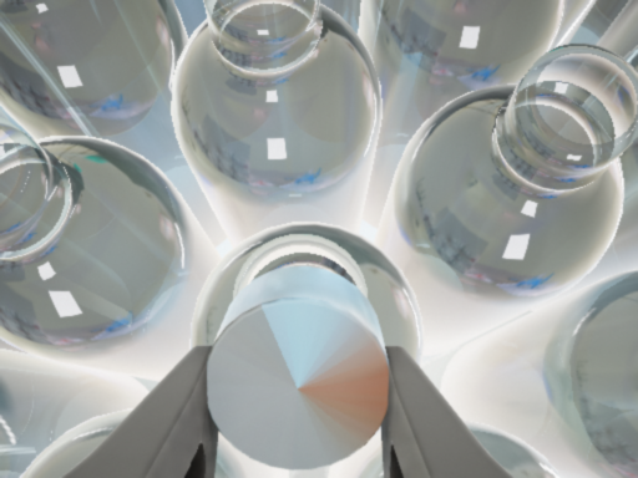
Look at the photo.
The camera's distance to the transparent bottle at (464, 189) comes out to 15.3 centimeters.
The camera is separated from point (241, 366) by 9.2 centimeters.
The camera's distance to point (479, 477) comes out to 6.3 centimeters.
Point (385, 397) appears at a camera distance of 9.3 centimeters.
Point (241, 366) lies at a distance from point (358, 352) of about 1.7 centimeters.
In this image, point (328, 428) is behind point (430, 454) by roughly 2.7 centimeters.
